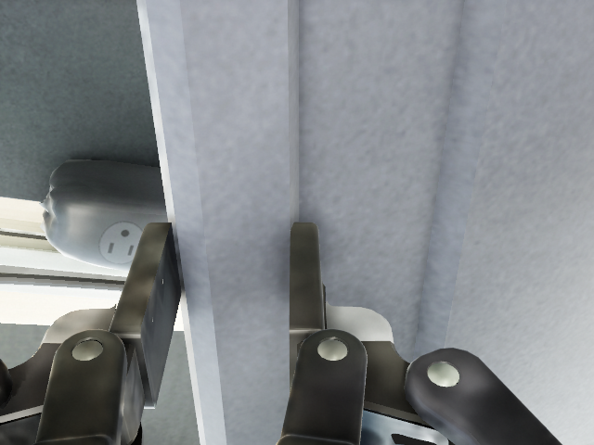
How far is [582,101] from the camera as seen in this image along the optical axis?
0.153 meters

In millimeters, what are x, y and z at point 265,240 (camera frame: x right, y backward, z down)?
(-7, -141, 4)

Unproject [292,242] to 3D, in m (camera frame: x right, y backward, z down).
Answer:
(-0.001, -0.138, 0.004)

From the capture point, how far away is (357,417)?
0.098 metres

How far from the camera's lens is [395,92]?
0.141 m

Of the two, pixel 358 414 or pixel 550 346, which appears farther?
pixel 550 346

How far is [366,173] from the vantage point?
0.494 feet

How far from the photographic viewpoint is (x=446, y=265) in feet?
0.565

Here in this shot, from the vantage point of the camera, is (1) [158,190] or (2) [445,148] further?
(1) [158,190]

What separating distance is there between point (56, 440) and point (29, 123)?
0.360 meters

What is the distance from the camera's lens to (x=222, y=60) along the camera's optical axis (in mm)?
115

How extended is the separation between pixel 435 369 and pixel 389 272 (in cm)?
6.8

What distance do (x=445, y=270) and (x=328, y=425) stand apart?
87 mm

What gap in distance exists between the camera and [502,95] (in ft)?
0.472

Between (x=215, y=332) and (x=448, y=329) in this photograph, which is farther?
(x=448, y=329)

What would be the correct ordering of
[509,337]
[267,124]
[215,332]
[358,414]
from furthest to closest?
[509,337] > [215,332] > [267,124] > [358,414]

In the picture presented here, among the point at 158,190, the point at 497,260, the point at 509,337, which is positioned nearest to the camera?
the point at 497,260

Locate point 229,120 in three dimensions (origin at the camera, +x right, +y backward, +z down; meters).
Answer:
(-0.013, -0.122, -0.020)

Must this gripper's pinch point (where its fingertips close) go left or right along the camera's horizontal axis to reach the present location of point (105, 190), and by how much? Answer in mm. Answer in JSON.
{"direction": "left", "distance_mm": 106}

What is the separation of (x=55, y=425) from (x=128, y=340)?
0.023 metres

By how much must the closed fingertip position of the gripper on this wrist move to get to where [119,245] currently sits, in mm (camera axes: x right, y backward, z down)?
(-98, -253, 7)

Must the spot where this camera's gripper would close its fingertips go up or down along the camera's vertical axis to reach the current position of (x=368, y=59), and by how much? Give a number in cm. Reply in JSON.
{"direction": "up", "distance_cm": 4.2}

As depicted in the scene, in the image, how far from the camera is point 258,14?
113 millimetres

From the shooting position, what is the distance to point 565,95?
0.150m

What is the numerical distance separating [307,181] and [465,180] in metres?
0.040

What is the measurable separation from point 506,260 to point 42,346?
120mm

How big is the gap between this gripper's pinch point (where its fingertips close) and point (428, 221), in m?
0.051
